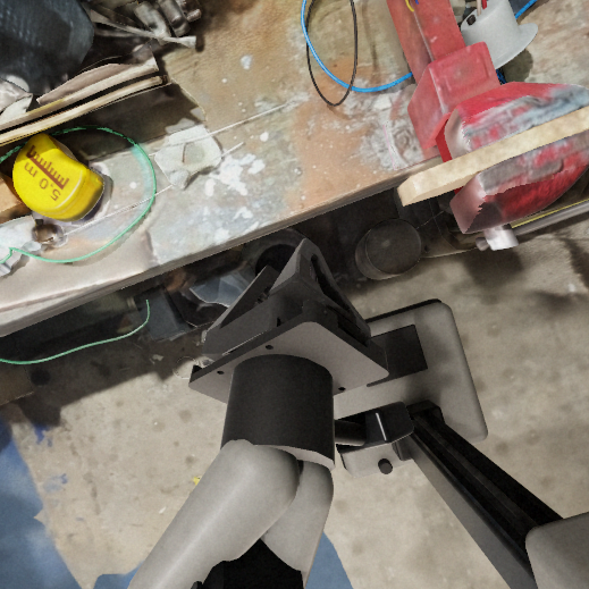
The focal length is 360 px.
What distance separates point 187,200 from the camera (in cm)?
38.8

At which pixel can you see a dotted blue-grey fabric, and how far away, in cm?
(32, 28), 30.9 cm

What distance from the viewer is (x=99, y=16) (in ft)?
1.112

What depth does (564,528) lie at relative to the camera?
36.0 centimetres

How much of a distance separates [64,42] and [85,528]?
1589 millimetres

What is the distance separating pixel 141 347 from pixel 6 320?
0.979 metres

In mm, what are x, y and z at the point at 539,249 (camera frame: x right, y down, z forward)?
(891, -162, 1327)

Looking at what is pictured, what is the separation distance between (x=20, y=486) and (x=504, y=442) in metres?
1.822

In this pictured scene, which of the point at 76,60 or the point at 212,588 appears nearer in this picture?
the point at 212,588

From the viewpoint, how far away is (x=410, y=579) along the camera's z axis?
4.257 feet

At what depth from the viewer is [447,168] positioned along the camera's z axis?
0.906ft

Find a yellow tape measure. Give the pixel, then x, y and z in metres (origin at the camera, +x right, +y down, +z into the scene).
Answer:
(47,170), at (-0.243, -0.121, 0.351)

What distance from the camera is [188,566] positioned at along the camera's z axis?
129 mm

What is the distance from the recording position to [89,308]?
4.314 ft

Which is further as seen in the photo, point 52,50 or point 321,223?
point 321,223

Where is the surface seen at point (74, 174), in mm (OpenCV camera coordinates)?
(-216, -117, 351)

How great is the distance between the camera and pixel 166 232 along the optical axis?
1.270ft

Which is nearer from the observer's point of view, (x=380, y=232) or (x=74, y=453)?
(x=380, y=232)

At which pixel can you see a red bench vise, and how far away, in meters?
(478, 115), 0.284 meters

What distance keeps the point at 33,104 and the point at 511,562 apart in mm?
844
